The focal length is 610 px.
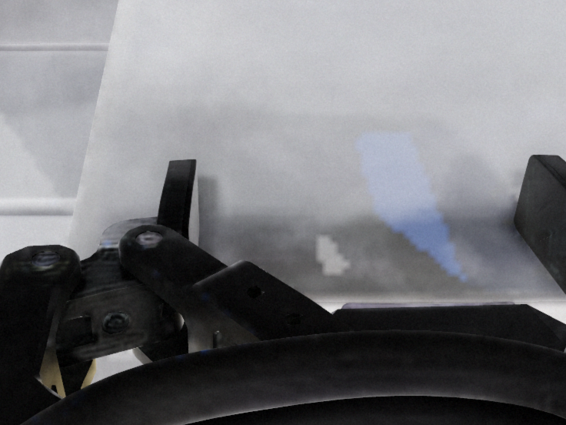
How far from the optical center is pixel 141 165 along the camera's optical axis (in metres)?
0.179

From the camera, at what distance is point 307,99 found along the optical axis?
19.8cm

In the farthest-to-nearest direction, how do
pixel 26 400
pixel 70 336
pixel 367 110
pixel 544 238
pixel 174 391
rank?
pixel 367 110 → pixel 544 238 → pixel 70 336 → pixel 26 400 → pixel 174 391

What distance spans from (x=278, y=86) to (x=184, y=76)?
0.032 m

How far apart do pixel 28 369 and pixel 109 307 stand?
0.028 metres

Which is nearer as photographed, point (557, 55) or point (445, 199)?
point (445, 199)

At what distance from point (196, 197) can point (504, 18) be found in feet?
0.460

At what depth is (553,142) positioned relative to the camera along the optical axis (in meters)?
0.189

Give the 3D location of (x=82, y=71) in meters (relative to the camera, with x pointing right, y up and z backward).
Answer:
(-0.139, 0.098, -0.420)

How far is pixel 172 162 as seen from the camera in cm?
15.2

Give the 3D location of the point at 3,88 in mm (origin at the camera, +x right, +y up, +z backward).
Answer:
(-190, 84, -406)

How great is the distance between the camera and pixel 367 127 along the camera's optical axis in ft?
0.626

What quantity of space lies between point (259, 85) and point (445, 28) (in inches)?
2.83

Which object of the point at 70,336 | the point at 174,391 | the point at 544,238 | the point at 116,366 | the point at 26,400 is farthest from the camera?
the point at 116,366

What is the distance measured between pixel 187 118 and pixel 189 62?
0.027 m

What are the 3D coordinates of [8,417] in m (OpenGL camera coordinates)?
(-0.035, -0.026, -0.076)

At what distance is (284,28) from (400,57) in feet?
0.137

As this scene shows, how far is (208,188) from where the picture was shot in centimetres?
17.4

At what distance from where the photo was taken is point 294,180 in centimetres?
17.7

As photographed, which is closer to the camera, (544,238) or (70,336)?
(70,336)

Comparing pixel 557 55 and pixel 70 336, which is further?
pixel 557 55

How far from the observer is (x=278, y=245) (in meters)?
0.163

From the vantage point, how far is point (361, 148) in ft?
0.608
